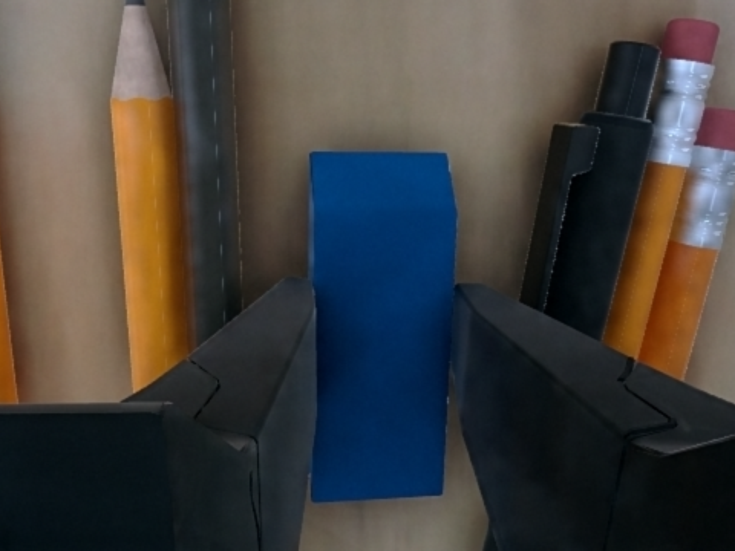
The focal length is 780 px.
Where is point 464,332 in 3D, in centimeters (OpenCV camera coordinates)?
(1.2, 0.7, 10.1)

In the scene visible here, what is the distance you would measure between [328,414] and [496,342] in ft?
0.099

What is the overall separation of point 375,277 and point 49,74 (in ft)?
0.165

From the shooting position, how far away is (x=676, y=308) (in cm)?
11.6

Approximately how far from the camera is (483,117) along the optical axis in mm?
112

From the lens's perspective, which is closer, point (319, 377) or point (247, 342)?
point (247, 342)

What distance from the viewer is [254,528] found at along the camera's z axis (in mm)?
61

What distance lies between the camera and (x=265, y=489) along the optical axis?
0.213 ft

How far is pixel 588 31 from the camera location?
0.366 feet

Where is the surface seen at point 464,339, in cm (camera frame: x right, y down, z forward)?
(1.2, 0.8, 10.1)

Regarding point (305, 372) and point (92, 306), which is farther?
point (92, 306)

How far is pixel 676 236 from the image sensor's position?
115 mm

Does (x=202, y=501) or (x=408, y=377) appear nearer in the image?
(x=202, y=501)

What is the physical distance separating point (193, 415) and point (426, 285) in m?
0.049

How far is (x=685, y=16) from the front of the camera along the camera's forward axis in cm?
11.4

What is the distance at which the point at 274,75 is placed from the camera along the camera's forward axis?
0.105 metres

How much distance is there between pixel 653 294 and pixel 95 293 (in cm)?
8.0
